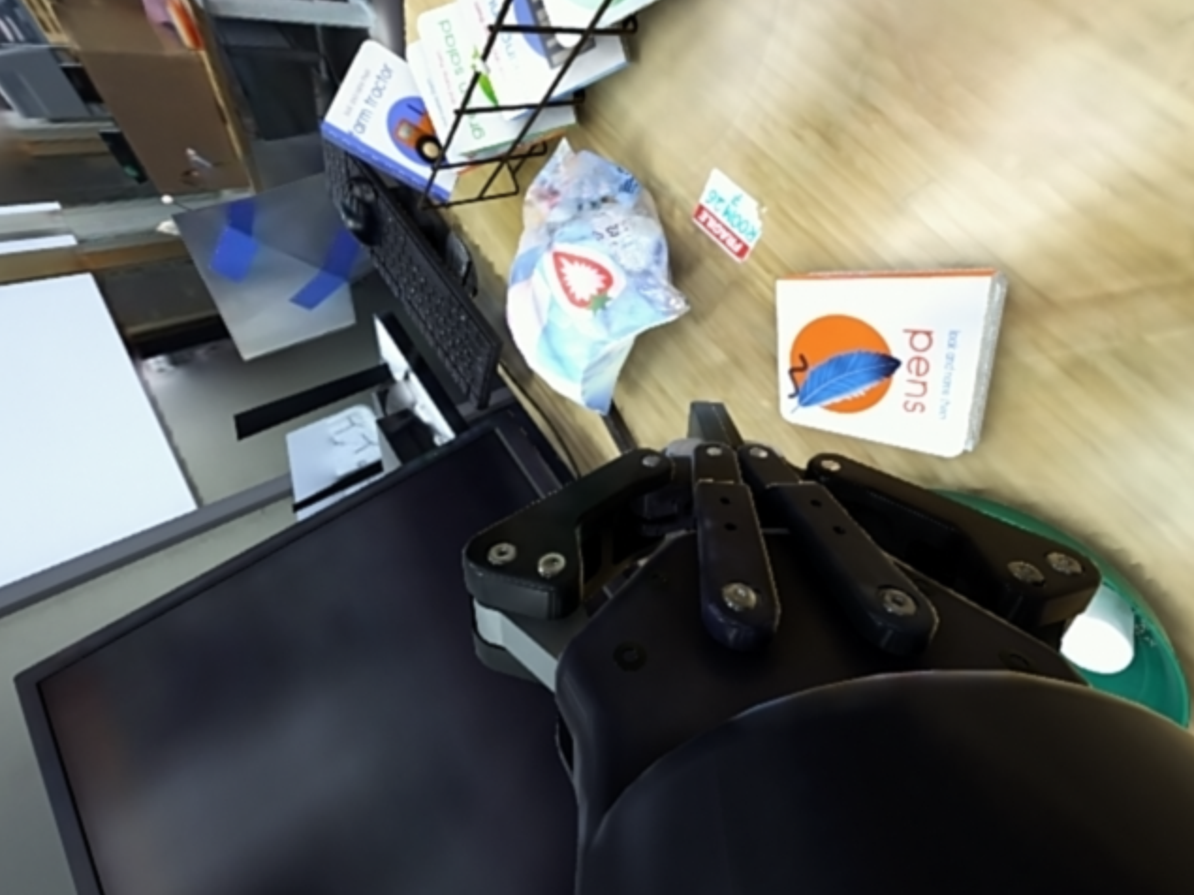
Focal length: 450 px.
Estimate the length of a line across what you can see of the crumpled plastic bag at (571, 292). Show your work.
Physical size ~ 15.5 cm
Endpoints: (523, 355), (650, 193)
Apparent size = sqrt((650 - 523)**2 + (355 - 193)**2) = 206 px
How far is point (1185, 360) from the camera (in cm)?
17.8
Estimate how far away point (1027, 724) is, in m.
0.036
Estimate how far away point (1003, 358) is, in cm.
22.0
